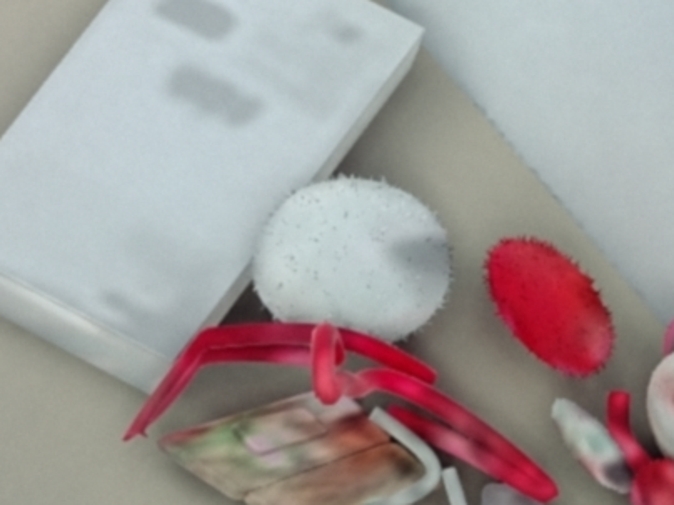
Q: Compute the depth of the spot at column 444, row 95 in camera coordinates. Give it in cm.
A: 90.3
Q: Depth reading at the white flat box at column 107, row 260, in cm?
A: 78.7
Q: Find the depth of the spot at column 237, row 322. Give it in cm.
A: 81.4
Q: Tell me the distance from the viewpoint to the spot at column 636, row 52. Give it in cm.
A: 82.3
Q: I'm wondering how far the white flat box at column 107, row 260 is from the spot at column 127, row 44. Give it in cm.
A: 9.9
